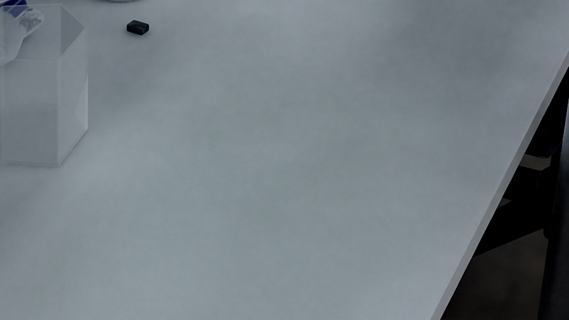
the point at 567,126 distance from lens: 1.8 m
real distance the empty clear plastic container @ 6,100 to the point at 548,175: 1.4 m
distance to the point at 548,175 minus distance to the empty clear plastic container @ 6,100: 1.3 m
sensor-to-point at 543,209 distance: 3.0 m
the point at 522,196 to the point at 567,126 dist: 1.2 m
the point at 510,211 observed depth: 3.0 m
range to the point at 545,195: 3.0 m
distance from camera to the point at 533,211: 3.0 m
